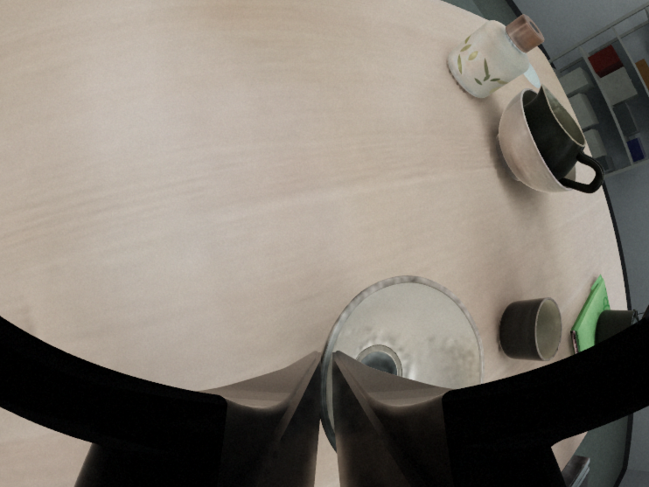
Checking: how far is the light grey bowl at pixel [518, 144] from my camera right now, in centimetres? about 25.8 cm
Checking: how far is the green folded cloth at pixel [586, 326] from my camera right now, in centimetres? about 32.4 cm
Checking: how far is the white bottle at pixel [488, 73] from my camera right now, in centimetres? about 27.2 cm
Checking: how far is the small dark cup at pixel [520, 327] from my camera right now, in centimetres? about 22.9 cm
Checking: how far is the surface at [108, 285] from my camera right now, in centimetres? about 14.4 cm
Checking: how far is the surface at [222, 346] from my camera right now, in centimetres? about 16.4 cm
